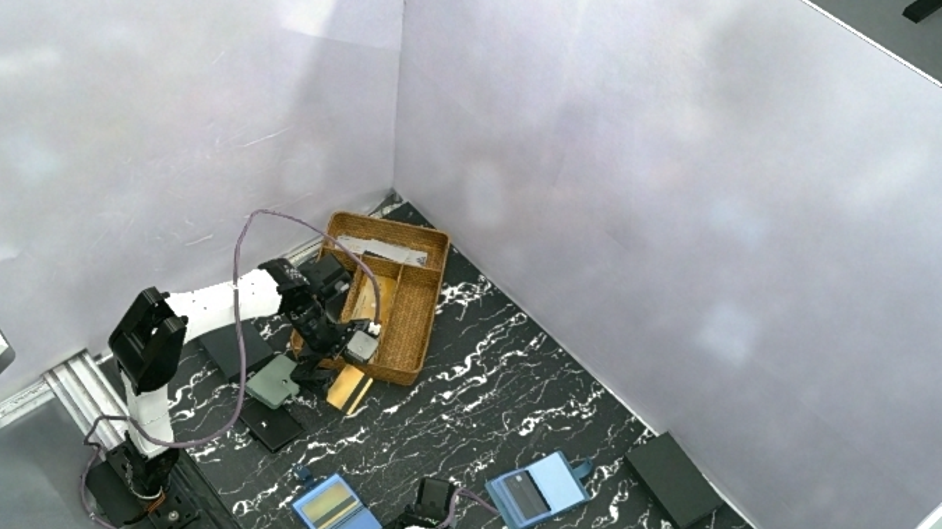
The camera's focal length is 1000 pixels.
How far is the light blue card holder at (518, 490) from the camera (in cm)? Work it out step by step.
Physical size ≈ 10.2 cm
Opposite edges: (533, 462), (556, 515)
Size in the image = sqrt((556 - 533)^2 + (515 - 462)^2) = 58 px
Depth = focal length * physical size / size in the image = 1000 * 10.2 / 58 = 175.9 cm
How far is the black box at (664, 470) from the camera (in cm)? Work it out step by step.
Physical size ≈ 16.1 cm
Opposite edges: (644, 444), (701, 519)
Size in the image = sqrt((701 - 644)^2 + (519 - 444)^2) = 94 px
Depth = focal length * physical size / size in the image = 1000 * 16.1 / 94 = 171.3 cm
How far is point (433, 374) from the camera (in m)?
1.928
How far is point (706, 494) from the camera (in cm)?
177.7
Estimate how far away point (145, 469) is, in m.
1.630
